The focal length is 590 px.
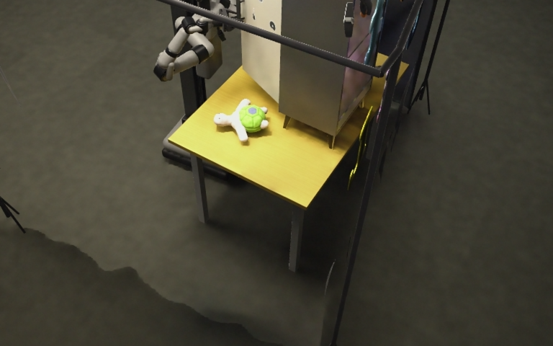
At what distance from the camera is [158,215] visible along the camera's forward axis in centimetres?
358.6

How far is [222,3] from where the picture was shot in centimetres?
318.8

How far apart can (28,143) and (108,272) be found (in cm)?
120.7

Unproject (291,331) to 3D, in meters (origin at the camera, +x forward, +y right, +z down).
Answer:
(3.117, 0.082, 0.839)

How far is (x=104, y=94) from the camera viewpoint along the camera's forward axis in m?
4.266

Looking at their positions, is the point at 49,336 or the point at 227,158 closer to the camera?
the point at 227,158

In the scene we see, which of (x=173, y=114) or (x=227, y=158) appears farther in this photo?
(x=173, y=114)

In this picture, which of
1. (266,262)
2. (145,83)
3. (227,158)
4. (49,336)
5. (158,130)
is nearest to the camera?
(227,158)

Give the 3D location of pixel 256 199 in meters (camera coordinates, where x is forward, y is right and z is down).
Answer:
(3.679, -0.124, 0.164)

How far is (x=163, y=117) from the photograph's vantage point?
4.122 meters

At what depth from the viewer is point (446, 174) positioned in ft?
12.591

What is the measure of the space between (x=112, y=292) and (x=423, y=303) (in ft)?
5.604

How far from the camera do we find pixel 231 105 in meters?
3.127

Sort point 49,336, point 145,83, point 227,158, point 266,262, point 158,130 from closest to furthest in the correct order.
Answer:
point 227,158, point 49,336, point 266,262, point 158,130, point 145,83

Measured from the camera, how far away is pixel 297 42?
1461 mm

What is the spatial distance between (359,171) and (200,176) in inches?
44.90

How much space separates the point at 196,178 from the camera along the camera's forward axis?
127.33 inches

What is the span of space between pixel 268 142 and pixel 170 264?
969mm

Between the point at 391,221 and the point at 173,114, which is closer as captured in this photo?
the point at 391,221

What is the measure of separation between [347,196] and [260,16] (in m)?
1.421

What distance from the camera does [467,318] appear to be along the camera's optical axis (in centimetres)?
318.8

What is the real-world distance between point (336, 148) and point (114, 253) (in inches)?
56.90

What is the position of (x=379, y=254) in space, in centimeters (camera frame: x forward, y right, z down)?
(343.8, 59.8, 47.2)
